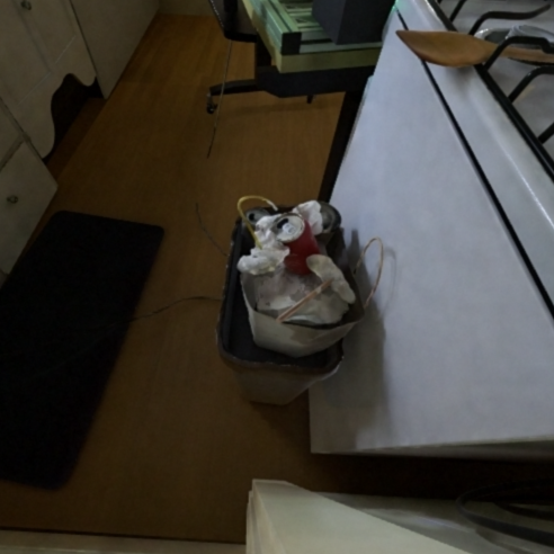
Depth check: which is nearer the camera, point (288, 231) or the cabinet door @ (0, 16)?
Point (288, 231), I think.
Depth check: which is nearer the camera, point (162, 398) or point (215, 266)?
Point (162, 398), I think.
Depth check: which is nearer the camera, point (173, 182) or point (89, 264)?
Point (89, 264), I think.
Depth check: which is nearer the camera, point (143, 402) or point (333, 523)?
Point (333, 523), I think.
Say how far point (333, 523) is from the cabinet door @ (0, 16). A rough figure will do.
Somewhere around 64 inches.
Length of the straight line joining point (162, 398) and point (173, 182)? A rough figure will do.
38 inches or so.
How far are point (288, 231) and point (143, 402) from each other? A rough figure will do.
Estimated: 32 inches.
